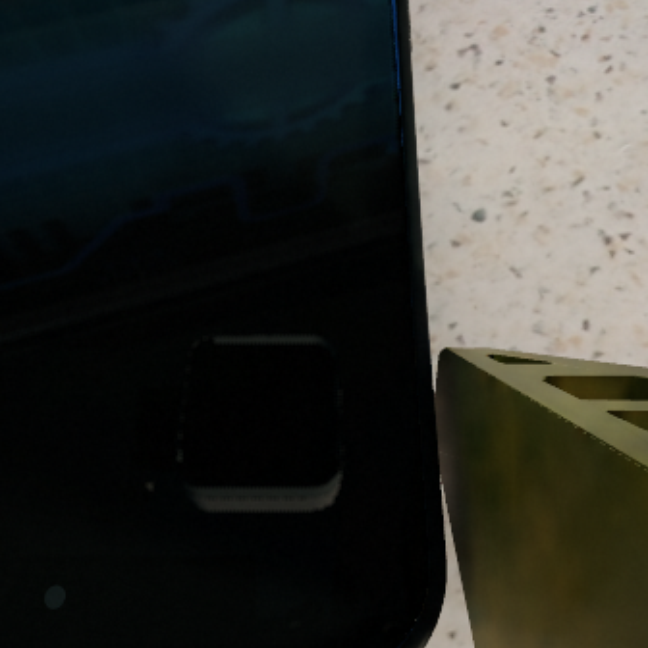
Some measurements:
Tell me the distance from the viewpoint to the spot at pixel column 512, row 346. -> 13.2 centimeters
Is the spot at pixel column 620, row 166 more than 5.7 centimeters from where the picture was taken? (yes/no) -> yes
Determine the distance from the spot at pixel column 359, row 510 to the spot at pixel column 220, row 78. -> 6.3 centimeters
